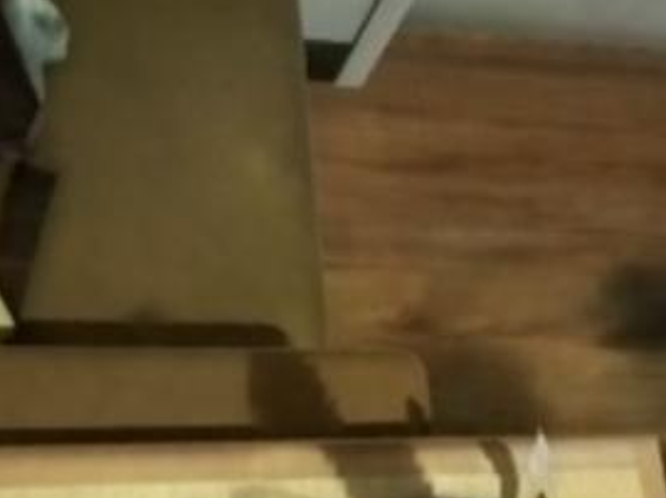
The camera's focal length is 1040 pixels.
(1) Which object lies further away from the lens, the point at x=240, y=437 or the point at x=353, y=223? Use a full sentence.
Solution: When the point at x=240, y=437 and the point at x=353, y=223 are compared by camera distance, the farther is the point at x=353, y=223.
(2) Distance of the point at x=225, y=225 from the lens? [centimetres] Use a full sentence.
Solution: From the viewpoint of this photo, the point at x=225, y=225 is 96.6 cm away.
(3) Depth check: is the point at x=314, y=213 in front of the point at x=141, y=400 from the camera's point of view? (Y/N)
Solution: N.
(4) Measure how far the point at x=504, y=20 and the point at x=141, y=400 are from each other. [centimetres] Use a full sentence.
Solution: The direct distance between the point at x=504, y=20 and the point at x=141, y=400 works out to 120.5 cm.
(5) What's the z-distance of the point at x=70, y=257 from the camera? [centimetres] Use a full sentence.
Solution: In this image, the depth of the point at x=70, y=257 is roughly 90.2 cm.
